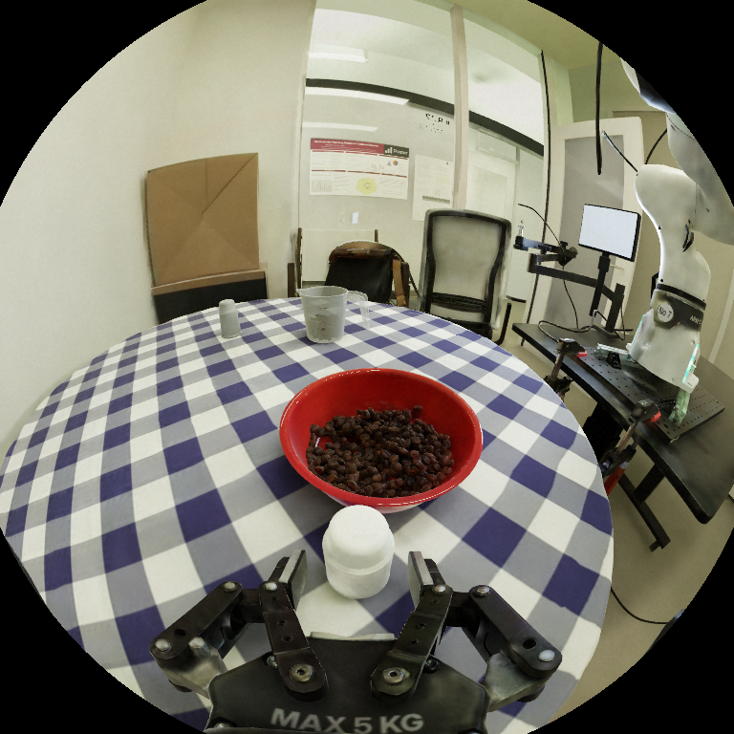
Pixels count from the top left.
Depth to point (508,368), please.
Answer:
About 41.4 centimeters.
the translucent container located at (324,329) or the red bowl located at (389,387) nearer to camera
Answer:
The red bowl.
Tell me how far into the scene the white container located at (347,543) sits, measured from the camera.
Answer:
About 11.1 centimeters.
